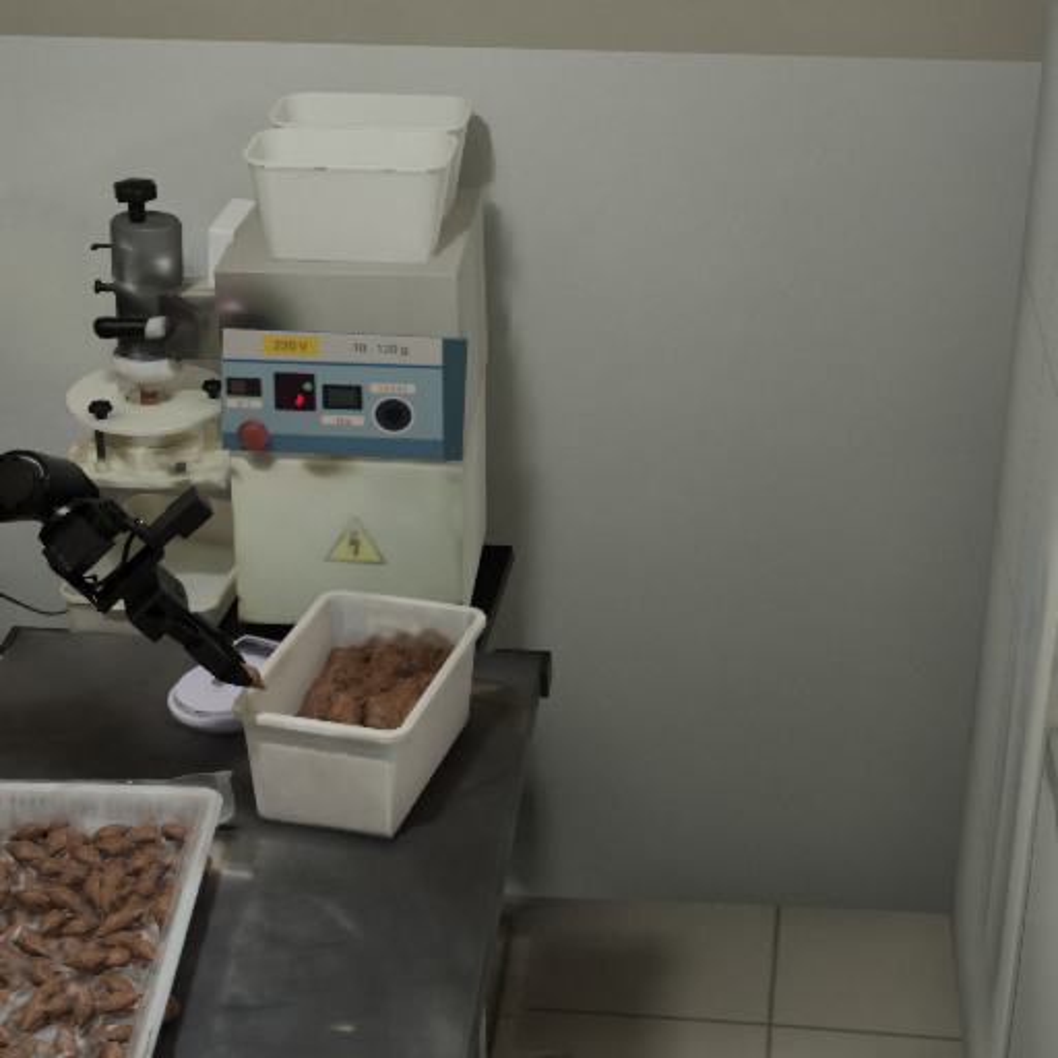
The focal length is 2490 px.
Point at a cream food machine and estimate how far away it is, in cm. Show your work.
Position in the image: (341, 230)
Edges: (113, 371), (487, 357)
Size in the image = √((487 - 113)² + (371 - 357)²) = 374 px
Physical size ≈ 55.9 cm
Distance = focal length · physical size / size in the image = 2490 · 55.9 / 374 = 372.2 cm
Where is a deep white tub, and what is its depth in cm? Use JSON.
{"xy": [317, 790], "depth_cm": 297.7}
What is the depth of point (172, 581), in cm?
285.7
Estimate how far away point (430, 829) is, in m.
3.010
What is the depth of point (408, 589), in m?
3.718
